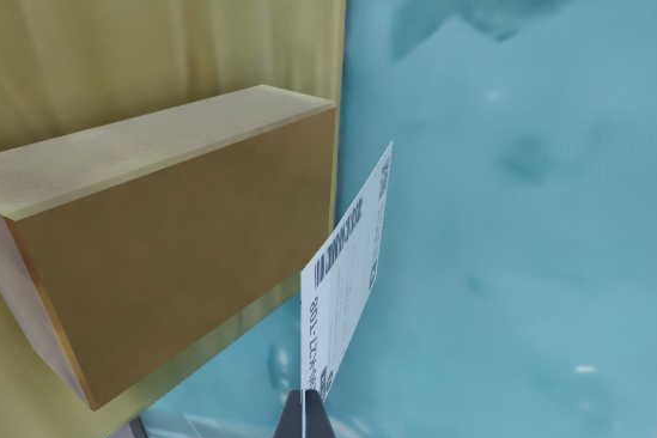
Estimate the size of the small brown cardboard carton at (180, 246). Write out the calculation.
True span ≈ 15.1 cm
Opposite edges: (1, 293), (330, 208)
Apparent span = sqrt((330 - 1)^2 + (293 - 208)^2) = 340 px
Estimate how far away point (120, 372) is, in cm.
16.4
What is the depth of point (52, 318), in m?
0.135
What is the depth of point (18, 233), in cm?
11.6
